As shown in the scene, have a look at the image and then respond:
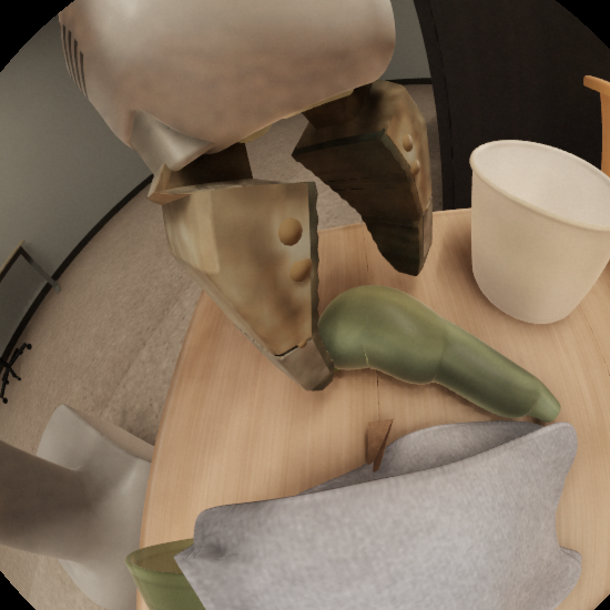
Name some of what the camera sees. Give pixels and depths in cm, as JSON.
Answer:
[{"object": "white round tub", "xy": [534, 241], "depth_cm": 8.8}, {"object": "green vegetable", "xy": [387, 347], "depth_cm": 11.7}]

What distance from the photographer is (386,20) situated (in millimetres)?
41

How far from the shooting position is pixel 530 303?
0.113m

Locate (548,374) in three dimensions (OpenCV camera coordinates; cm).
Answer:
(13.1, 3.5, 10.5)

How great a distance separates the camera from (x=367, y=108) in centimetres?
7.9

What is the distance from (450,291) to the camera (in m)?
0.160

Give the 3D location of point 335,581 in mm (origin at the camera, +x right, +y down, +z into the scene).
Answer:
(6, 64, 41)

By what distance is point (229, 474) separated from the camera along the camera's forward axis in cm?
13.2

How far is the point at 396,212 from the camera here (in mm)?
114

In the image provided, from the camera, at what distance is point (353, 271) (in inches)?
7.83

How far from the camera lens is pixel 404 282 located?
17.7 centimetres

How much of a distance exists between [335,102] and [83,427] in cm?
69.3

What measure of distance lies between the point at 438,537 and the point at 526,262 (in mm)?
118

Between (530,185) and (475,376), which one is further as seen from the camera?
(530,185)

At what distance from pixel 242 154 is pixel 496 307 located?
0.159m

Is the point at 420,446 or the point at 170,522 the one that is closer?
the point at 420,446

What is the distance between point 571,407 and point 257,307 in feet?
0.524

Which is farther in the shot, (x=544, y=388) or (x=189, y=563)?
(x=544, y=388)
